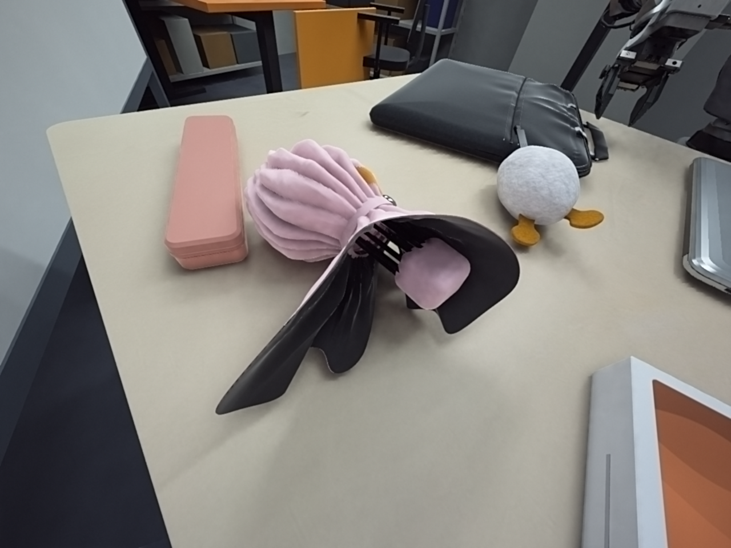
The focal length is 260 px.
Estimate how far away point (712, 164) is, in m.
0.358
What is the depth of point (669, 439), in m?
0.116
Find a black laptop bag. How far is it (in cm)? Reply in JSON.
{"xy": [453, 111], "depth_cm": 35.5}
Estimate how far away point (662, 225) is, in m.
0.281
